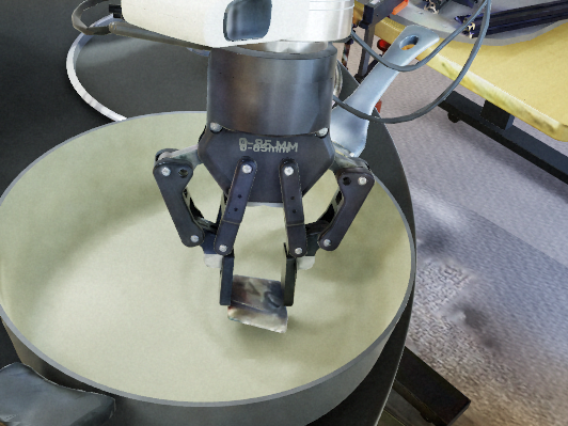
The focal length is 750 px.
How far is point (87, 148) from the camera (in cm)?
55.6
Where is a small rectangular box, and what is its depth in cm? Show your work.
Pixel: (262, 302)
Endpoints: (255, 326), (264, 278)
Span in the image = √((264 - 255)² + (326 - 278)²) = 49 px
True span ≈ 3.4 cm
Depth = focal length · true span / span in the image = 750 · 3.4 / 49 = 52.0 cm
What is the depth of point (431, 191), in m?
1.91
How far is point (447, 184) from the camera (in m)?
1.94
